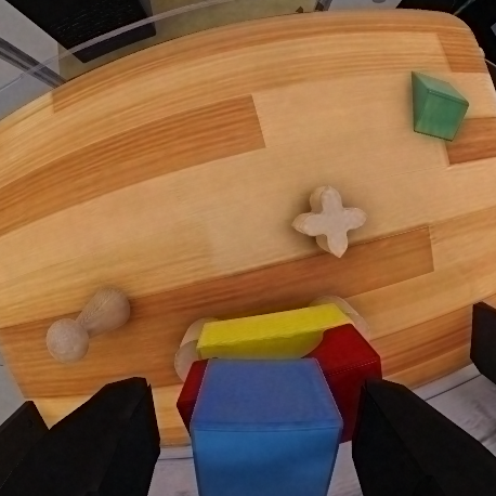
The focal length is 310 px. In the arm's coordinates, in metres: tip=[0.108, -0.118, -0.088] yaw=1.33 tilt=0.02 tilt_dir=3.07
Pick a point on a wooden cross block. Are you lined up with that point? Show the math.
Wooden cross block: pixel (331, 225)
Spot straight below the gripper: (256, 405)
Offset right in the image ≈ 0.036 m
Offset up in the image ≈ 0.046 m
Image right, in the arm's axes = (cos(yaw), sin(yaw)) = (cos(1.33), sin(1.33)) = (0.238, 0.971)
Image up, in the arm's axes = (-sin(yaw), cos(yaw)) = (-0.971, 0.238)
Move = offset right × image right + offset up × image up = 0.036 × (0.238, 0.971) + 0.046 × (-0.971, 0.238) = (-0.036, 0.046) m
Target = tip + move = (0.108, -0.118) + (-0.036, 0.046) = (0.072, -0.072) m
Length of the move = √((-0.036)² + 0.046²) = 0.058 m
Lined up (within 0.02 m)? 0.058 ≥ 0.02, so no
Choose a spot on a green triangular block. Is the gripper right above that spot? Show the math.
Green triangular block: pixel (429, 116)
Spot straight below the gripper: (256, 405)
Offset right in the image ≈ 0.101 m
Offset up in the image ≈ 0.109 m
Image right, in the arm's axes = (cos(yaw), sin(yaw)) = (cos(1.33), sin(1.33)) = (0.238, 0.971)
Image up, in the arm's axes = (-sin(yaw), cos(yaw)) = (-0.971, 0.238)
Move = offset right × image right + offset up × image up = 0.101 × (0.238, 0.971) + 0.109 × (-0.971, 0.238) = (-0.082, 0.124) m
Target = tip + move = (0.108, -0.118) + (-0.082, 0.124) = (0.026, 0.006) m
Length of the move = √((-0.082)² + 0.124²) = 0.149 m
Lined up (within 0.02 m)? 0.149 ≥ 0.02, so no
